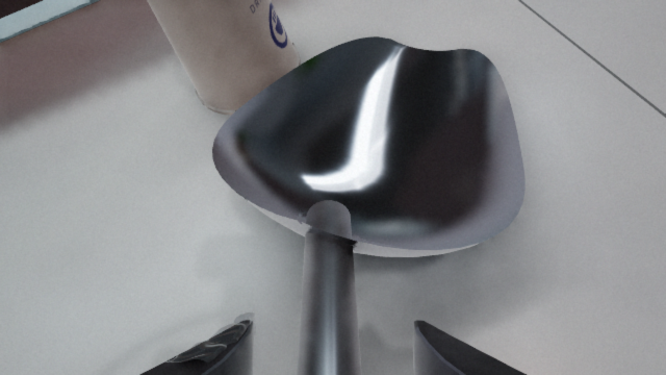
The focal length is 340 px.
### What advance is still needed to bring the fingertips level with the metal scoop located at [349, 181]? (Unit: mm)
93

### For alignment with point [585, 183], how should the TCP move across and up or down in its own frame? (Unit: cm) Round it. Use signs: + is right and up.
12, 3

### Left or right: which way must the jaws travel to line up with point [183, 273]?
left

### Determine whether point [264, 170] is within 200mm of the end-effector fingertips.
yep

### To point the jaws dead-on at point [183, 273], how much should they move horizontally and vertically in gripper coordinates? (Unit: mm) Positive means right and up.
-78, -13

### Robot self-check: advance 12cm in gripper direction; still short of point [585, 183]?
nope

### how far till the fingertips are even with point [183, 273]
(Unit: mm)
81

